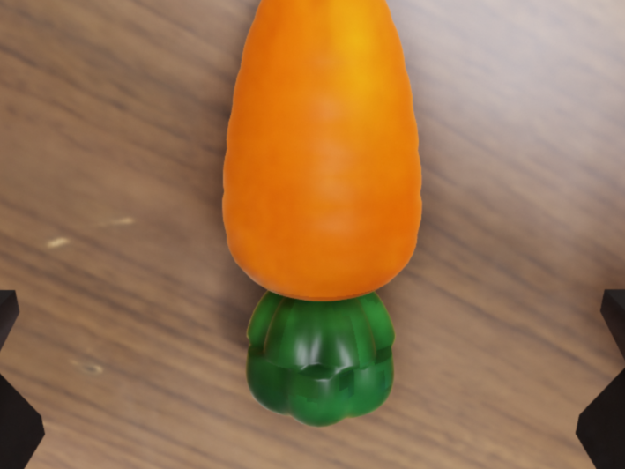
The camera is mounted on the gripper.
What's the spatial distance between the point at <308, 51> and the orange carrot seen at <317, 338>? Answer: Approximately 5.4 centimetres.
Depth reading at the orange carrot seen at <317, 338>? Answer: Approximately 12.1 centimetres.
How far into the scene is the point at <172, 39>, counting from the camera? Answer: Approximately 13.7 centimetres.
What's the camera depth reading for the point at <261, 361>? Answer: Approximately 12.5 centimetres.
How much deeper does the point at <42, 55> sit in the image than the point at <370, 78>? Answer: Approximately 3.5 centimetres.
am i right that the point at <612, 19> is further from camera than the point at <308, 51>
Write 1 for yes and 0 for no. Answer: 1
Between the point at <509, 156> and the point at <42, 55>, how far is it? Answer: Approximately 10.9 centimetres.
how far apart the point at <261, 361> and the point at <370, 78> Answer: Approximately 6.0 centimetres.
